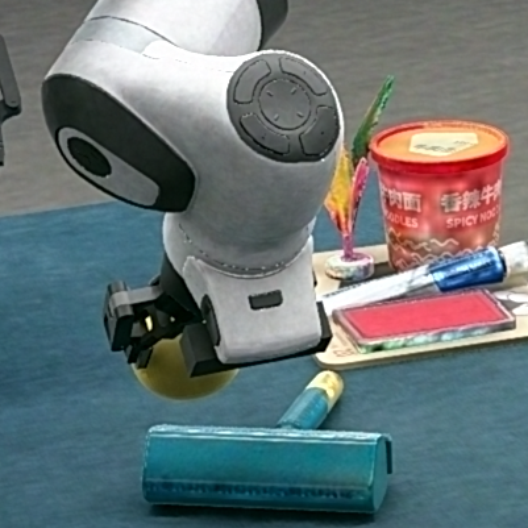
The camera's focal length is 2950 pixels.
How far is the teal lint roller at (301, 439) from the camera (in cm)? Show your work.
Real size ≈ 17.4 cm
Edge pixels: (147, 433), (392, 444)
Size in the image = √((392 - 147)² + (444 - 433)²) = 245 px
Depth = focal length × real size / size in the image = 2950 × 17.4 / 245 = 209.5 cm
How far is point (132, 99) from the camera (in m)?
1.713
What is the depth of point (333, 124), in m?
1.713
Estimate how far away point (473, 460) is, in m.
2.165
